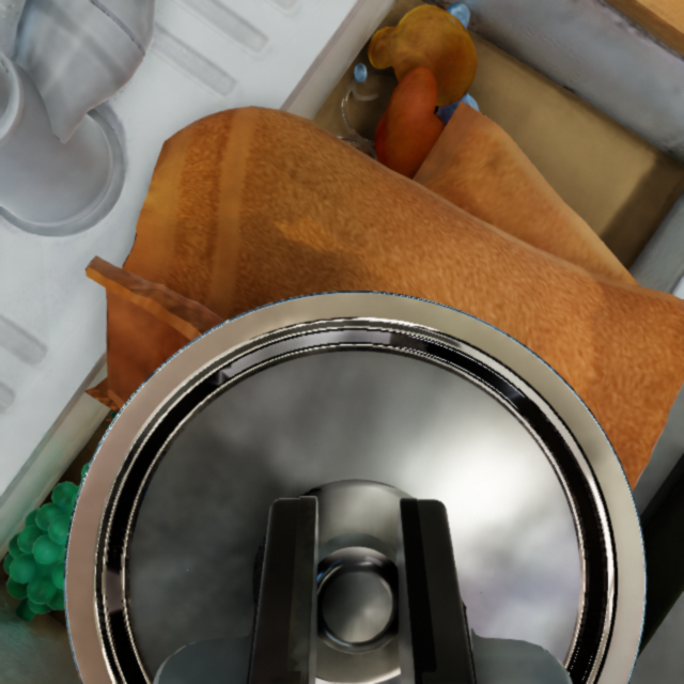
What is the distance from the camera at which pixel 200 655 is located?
0.103 meters

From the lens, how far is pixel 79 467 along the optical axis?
1.211ft

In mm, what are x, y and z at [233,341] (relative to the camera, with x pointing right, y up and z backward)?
(-19, 0, -142)

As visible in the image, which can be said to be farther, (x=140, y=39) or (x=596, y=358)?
(x=596, y=358)

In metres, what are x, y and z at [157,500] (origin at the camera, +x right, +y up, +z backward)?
(-0.033, -0.028, -0.144)

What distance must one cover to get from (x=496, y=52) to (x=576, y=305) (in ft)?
0.518

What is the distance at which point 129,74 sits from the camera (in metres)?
0.228

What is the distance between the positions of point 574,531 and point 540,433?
1.8cm

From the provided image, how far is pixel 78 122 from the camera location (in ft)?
0.744

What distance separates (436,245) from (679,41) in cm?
12.0

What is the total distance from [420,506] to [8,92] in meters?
0.145

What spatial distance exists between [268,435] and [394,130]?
0.211m

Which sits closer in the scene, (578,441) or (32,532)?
(578,441)

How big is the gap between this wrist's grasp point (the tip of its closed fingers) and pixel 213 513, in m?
0.027

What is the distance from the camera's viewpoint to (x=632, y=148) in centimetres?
36.3

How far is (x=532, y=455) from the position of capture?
144 millimetres

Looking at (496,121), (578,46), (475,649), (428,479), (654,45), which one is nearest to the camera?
(475,649)

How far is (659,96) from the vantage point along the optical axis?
12.79 inches

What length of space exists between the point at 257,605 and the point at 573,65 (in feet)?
0.987

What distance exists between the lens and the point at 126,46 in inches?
8.67

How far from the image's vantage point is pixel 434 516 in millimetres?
123

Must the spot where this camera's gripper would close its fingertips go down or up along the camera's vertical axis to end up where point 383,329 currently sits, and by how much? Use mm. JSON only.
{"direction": "up", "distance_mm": 37}

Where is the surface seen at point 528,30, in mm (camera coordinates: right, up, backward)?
(78, 131, -343)

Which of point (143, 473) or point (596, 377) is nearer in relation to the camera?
point (143, 473)

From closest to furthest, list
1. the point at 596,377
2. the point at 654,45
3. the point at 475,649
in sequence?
the point at 475,649, the point at 596,377, the point at 654,45

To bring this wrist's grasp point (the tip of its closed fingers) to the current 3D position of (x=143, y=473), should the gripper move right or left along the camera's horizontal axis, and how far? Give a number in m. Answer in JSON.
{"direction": "left", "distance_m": 0.037}

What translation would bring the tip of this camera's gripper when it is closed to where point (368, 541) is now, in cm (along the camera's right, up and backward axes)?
(0.2, 0.0, -0.7)
